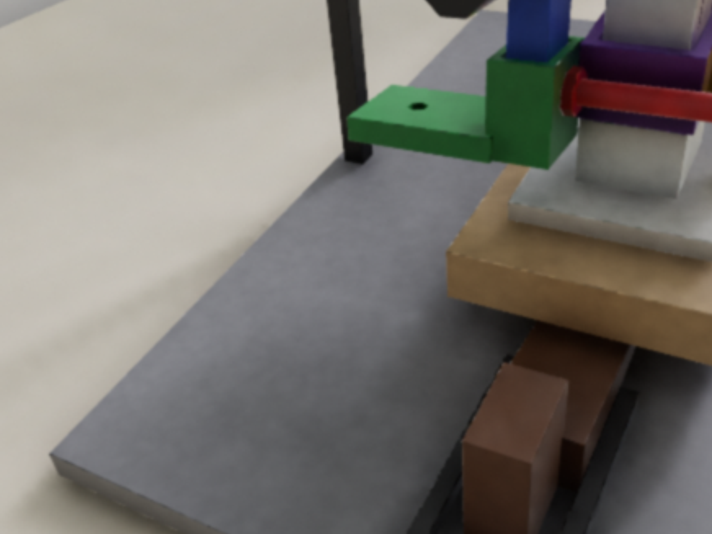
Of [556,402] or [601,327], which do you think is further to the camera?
[601,327]

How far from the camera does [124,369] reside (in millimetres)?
257

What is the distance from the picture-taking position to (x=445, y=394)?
0.736 ft

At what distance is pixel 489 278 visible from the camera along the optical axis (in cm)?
22.3

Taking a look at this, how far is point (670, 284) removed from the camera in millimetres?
207

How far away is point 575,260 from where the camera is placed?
217 millimetres

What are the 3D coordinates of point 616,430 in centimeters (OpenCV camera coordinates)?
(6.1, 3.8, 20.5)

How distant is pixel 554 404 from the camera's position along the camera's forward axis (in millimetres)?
175

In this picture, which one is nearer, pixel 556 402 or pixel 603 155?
pixel 556 402

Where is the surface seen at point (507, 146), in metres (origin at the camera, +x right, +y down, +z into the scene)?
(0.037, -0.030, 0.215)

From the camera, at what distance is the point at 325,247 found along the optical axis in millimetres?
279

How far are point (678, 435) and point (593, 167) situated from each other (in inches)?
2.77

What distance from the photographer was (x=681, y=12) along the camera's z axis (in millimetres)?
199

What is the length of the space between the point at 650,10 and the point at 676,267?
60mm

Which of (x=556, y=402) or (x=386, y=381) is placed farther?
(x=386, y=381)

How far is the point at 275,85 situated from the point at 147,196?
9.7 centimetres

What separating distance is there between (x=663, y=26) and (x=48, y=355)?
0.20m

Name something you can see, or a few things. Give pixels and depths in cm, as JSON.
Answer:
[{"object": "wedge", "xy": [507, 436], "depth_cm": 17.0}, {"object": "red rod", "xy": [670, 106], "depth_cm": 19.9}, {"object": "green bracket", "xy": [497, 124], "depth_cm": 21.3}]
